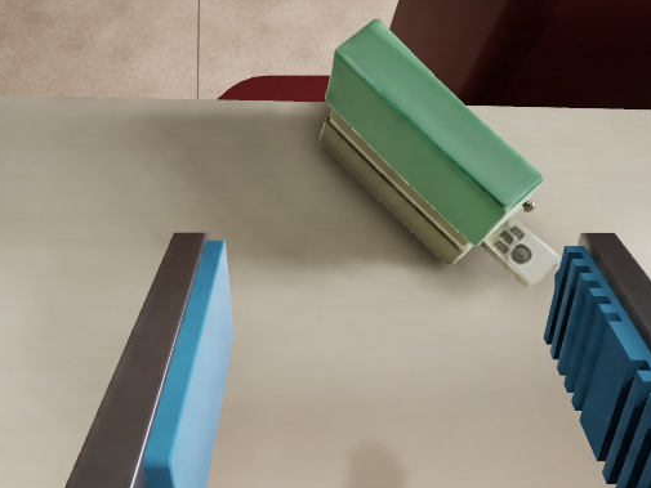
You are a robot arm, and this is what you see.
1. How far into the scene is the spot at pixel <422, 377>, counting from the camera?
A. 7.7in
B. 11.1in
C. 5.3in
A
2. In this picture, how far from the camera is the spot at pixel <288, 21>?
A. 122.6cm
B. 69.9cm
A
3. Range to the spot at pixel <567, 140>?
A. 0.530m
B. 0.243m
B
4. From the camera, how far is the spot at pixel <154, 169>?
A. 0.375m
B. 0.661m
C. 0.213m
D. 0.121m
C
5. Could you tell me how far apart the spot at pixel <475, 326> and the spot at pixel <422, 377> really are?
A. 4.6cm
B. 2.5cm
B
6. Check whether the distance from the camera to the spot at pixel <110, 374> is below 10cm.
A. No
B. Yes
A
